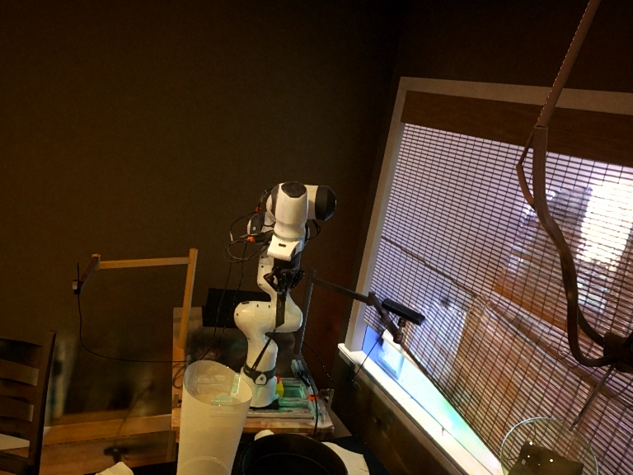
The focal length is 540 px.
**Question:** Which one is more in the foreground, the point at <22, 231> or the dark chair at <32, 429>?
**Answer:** dark chair at <32, 429>

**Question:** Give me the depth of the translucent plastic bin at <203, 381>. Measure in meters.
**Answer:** 1.69

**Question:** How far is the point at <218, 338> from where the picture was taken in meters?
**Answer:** 2.59

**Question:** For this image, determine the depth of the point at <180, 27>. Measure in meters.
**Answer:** 2.45

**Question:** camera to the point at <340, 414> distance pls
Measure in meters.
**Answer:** 3.32

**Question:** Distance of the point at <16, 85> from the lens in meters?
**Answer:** 2.25

